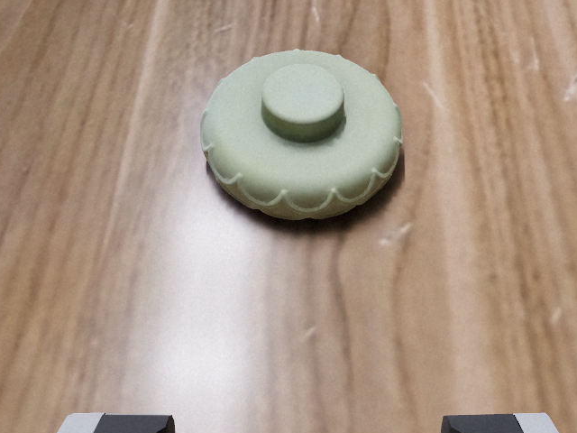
Let me know the depth of the spot at pixel (201, 426). I need it in metres.
0.190m
Tell me the distance between the camera and the spot at pixel (69, 248). I need it in metres.
0.222m
depth of the spot at pixel (114, 230)
I need it in metres.
0.225m
Need the farther of the spot at pixel (189, 348) and the spot at pixel (198, 118) from the camera.
the spot at pixel (198, 118)
how far between the spot at pixel (114, 230) and the spot at pixel (201, 426)
I need it in metres.
0.070m
The spot at pixel (101, 242) is how far from the camera? I need it in metres.
0.223m
how far away is the spot at pixel (198, 118) from the spot at pixel (283, 158)
I need it in metres.
0.047m
